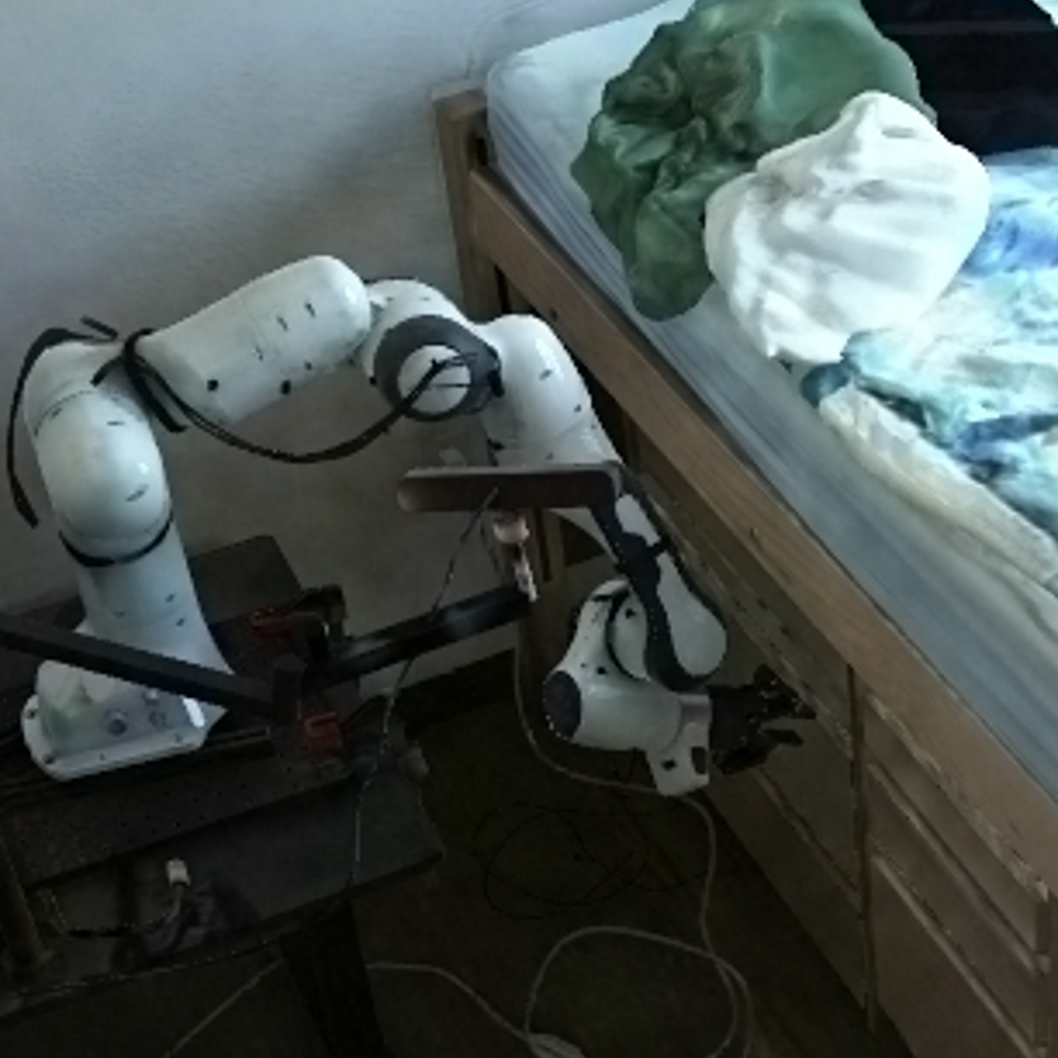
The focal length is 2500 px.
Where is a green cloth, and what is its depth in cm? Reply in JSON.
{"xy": [755, 50], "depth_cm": 265.6}
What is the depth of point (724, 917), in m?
3.397
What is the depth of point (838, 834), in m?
3.068
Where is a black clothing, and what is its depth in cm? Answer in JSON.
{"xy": [956, 53], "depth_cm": 269.5}
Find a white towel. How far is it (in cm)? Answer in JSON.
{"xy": [831, 267], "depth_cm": 247.4}
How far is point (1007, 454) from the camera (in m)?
2.279
